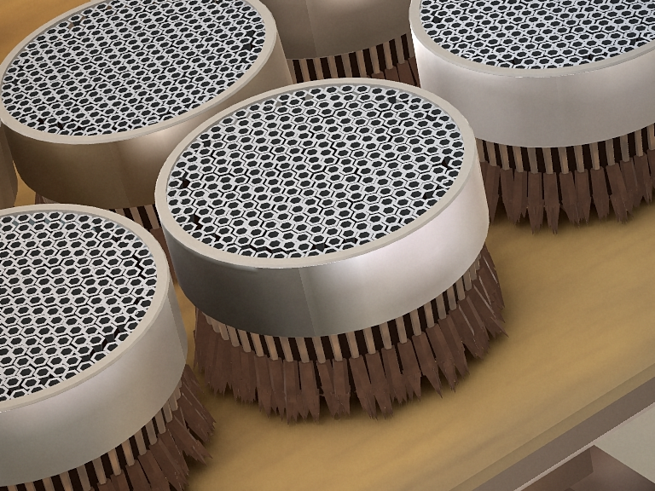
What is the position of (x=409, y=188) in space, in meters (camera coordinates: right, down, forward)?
(0.023, -0.016, 0.649)

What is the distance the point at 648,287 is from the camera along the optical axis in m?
0.685

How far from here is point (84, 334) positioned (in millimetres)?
632

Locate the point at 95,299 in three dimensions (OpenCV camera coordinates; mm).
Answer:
(-63, 15, 635)

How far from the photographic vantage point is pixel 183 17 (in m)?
0.754

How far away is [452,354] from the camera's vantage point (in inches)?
26.10

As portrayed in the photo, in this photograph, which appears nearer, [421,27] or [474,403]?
[474,403]

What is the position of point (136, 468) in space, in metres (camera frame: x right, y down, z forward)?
(-0.052, 0.060, 0.634)

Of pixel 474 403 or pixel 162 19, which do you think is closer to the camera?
pixel 474 403

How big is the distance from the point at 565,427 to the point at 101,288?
0.133 meters

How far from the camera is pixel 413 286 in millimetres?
641

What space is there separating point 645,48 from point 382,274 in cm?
11.4

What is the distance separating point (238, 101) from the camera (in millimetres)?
712

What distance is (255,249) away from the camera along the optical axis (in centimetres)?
64.9

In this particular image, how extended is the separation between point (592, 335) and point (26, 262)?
0.163 meters

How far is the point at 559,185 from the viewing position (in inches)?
28.06

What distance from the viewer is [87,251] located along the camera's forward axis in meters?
0.654

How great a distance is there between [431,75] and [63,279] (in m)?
0.138

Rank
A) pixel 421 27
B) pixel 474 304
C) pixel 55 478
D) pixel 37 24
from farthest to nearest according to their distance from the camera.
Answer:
pixel 37 24 > pixel 421 27 > pixel 474 304 > pixel 55 478

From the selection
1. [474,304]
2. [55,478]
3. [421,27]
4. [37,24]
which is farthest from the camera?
[37,24]

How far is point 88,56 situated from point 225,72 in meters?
0.051
